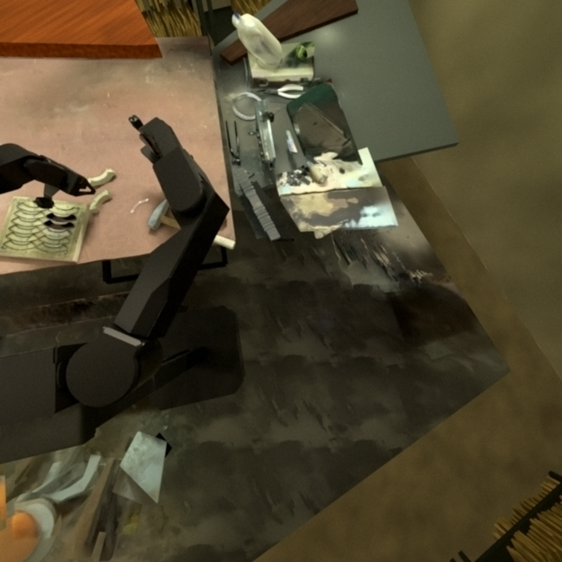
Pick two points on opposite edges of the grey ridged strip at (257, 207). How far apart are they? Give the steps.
Real size ≈ 30.5 cm
Edge pixels: (241, 167), (272, 241)
Size in the image = √((272 - 241)² + (241 - 167)²) = 80 px
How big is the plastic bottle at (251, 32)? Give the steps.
Real size ≈ 26.7 cm
Edge pixels: (233, 13), (278, 62)
Size in the image = √((278 - 233)² + (62 - 13)²) = 67 px
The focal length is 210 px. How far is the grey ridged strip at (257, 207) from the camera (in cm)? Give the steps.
Distance from the camera = focal length · real size / size in the image = 210 · 30.5 / 80 = 80.1 cm
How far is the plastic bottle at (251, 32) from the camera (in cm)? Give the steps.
Distance from the camera = focal length · real size / size in the image = 210 · 26.7 / 67 = 83.7 cm
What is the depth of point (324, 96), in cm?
94.5
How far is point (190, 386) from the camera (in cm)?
137.3
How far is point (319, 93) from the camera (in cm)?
94.5
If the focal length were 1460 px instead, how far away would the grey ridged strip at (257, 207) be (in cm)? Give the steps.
Distance from the camera = focal length · real size / size in the image = 1460 · 30.5 / 80 = 556.6 cm
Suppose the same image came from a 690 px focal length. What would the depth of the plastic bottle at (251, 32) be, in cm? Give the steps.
Distance from the camera = focal length · real size / size in the image = 690 · 26.7 / 67 = 275.0 cm
